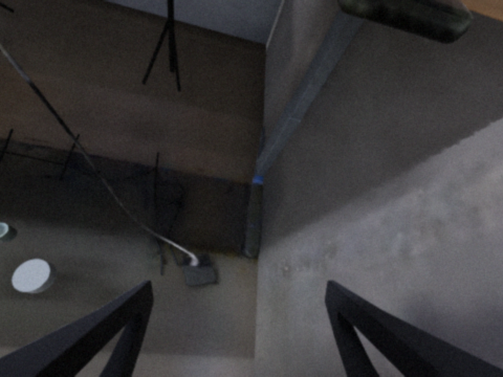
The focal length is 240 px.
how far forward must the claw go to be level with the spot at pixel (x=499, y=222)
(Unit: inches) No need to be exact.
For the fingertips to be even with the spot at pixel (x=499, y=222), the arm must advance 4 in.

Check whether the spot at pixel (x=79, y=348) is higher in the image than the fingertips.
No.

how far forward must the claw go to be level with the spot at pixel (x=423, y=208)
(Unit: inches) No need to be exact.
For the fingertips to be even with the spot at pixel (x=423, y=208), the arm must advance 7 in.

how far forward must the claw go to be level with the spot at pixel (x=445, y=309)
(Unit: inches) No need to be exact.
For the fingertips to be even with the spot at pixel (x=445, y=309), the arm must advance 4 in.

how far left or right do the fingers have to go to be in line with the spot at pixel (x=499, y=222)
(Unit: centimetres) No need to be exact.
The arm's lateral step to align the jaws with the spot at pixel (x=499, y=222) is 24 cm to the right.

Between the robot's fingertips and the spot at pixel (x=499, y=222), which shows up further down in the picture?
In the picture, the robot's fingertips appear further down.

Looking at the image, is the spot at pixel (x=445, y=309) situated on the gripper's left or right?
To bring the tool in line with the spot at pixel (x=445, y=309), nudge it right.

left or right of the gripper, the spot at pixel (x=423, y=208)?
For alignment with the spot at pixel (x=423, y=208), the direction of travel is right.

